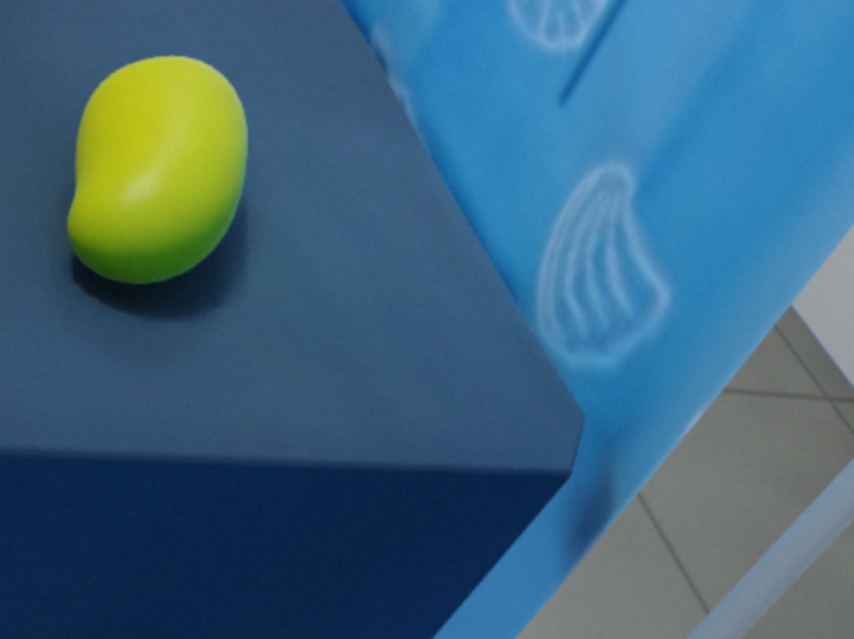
### Quick check: width of the yellow mango near (130, 204)? Roughly is fine.
6 cm

### Looking at this photo, what's the depth of the yellow mango near (130, 204)? Roughly is fine.
50 cm

